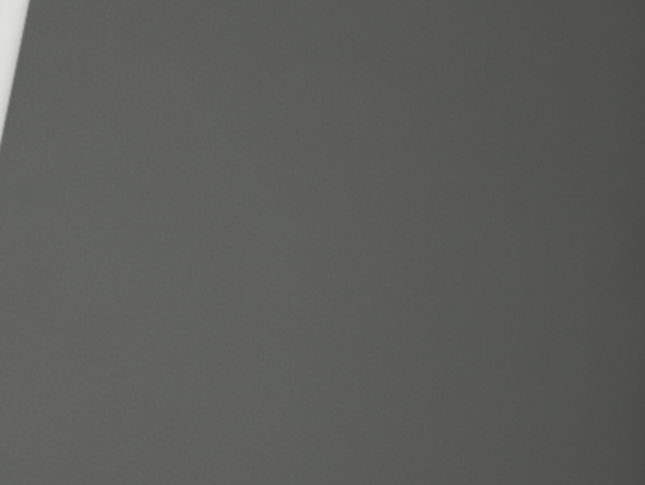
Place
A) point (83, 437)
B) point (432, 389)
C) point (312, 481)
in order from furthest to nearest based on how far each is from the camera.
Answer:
point (432, 389) > point (312, 481) > point (83, 437)

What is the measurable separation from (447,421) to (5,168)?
1.10 m

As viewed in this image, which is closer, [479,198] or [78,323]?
[78,323]

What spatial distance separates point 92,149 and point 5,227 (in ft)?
0.75

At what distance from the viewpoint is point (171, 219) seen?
2.40 m

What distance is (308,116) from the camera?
2.59m

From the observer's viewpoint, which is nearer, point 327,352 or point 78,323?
point 78,323

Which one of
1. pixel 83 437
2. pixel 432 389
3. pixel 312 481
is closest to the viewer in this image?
pixel 83 437

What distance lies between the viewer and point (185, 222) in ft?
7.94

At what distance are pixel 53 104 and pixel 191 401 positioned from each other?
62.5cm

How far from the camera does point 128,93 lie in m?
2.38

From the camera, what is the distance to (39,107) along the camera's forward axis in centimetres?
228.6

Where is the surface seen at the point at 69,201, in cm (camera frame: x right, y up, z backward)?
(-47.2, 7.6, -229.9)

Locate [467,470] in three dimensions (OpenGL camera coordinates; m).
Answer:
(0.316, -0.498, -2.720)

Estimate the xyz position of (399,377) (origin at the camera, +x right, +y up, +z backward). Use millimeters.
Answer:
(164, -288, -2650)

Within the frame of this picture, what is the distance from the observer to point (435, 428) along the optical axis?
2687 mm

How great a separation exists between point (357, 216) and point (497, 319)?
0.42 metres

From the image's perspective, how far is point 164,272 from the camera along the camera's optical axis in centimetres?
238.6

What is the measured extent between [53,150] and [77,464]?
58.3 centimetres

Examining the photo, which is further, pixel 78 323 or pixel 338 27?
pixel 338 27

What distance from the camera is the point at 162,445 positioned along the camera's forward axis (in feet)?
7.71

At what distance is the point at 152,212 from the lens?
2.38 meters

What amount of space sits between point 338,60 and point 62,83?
62.2 cm
